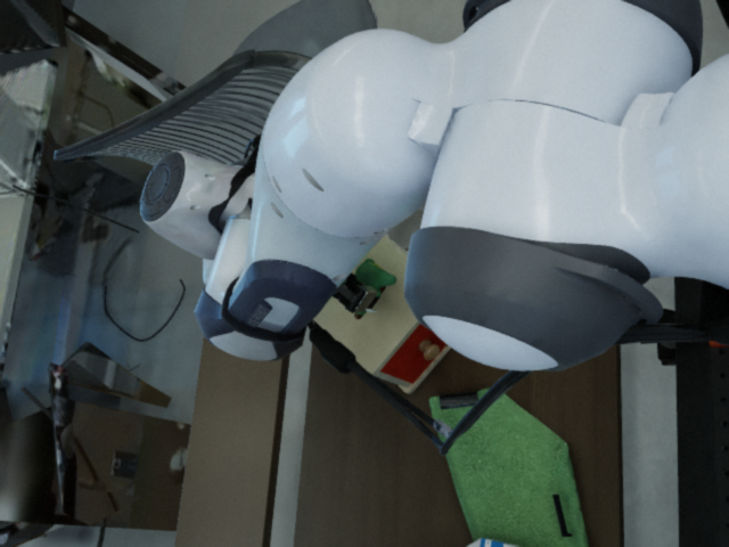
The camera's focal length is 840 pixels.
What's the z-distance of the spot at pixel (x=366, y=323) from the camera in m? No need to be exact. 1.06 metres
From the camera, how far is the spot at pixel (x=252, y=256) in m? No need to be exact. 0.58 metres
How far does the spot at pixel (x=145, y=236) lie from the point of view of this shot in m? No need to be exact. 2.59 metres
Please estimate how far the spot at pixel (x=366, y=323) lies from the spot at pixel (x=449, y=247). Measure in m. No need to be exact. 0.69 metres
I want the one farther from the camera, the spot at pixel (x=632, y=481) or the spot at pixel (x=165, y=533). The spot at pixel (x=165, y=533)
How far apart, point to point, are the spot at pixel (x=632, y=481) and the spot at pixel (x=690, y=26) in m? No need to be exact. 1.38 metres
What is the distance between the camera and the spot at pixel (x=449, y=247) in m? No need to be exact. 0.38 metres
